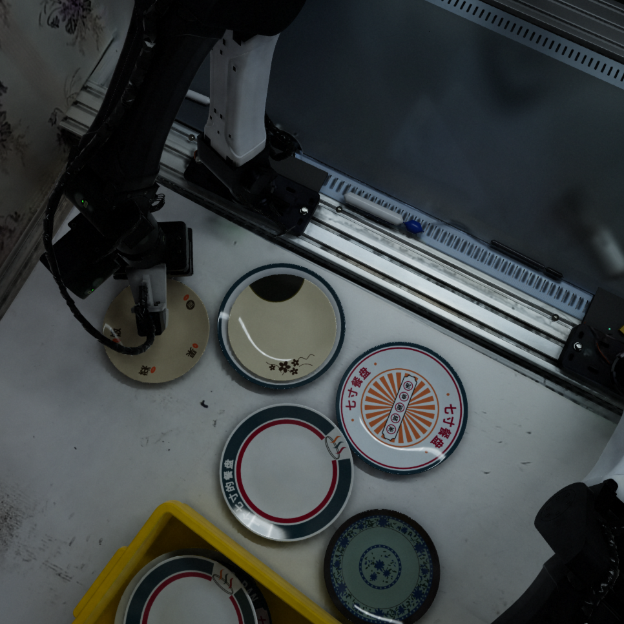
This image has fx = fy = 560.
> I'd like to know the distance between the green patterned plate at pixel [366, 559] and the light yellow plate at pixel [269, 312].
roughly 0.363 meters
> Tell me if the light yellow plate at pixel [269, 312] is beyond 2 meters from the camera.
no
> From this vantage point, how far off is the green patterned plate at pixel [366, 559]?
roughly 0.744 meters
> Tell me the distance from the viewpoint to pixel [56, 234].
roughly 0.835 meters
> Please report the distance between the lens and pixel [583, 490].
roughly 0.536 meters
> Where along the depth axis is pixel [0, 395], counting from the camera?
roughly 0.782 meters
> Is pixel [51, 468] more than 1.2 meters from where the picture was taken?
no
